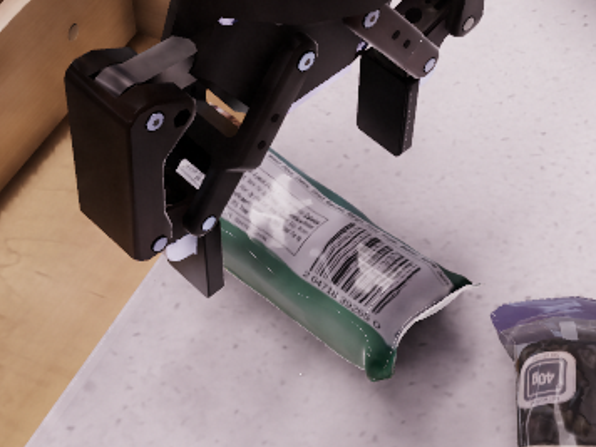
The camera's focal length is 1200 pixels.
1. distance camera the green snack bar at pixel 345,278
Give it in centimeters. Use a full sentence.
In this image, the depth of the green snack bar at pixel 345,278 is roughly 39.6cm.
2. If I drew a straight line from the green snack bar at pixel 345,278 to the point at 22,352, how long would it be? Give it in centimeters. Use a full sentence.
Between the green snack bar at pixel 345,278 and the point at 22,352, the distance is 25.1cm.
3. I want to know how far the point at 496,10 is from the camera. Give it in centimeters. Use a full sentence.
From the viewpoint of this photo, the point at 496,10 is 52.0cm away.
4. Check which of the point at 493,87 and the point at 409,295 is farther from the camera. Use a full sentence.
Of the pair the point at 493,87 and the point at 409,295, the one farther out is the point at 493,87.
5. the point at 434,47 or the point at 22,352 nearer to camera
Use a full sentence.
Of the point at 434,47 and the point at 22,352, the shallower in depth is the point at 434,47.
6. Work out which of the point at 292,385 and the point at 51,61 is closer to the camera. Use a full sentence.
Weighing the point at 292,385 against the point at 51,61 for camera distance, the nearer is the point at 292,385.
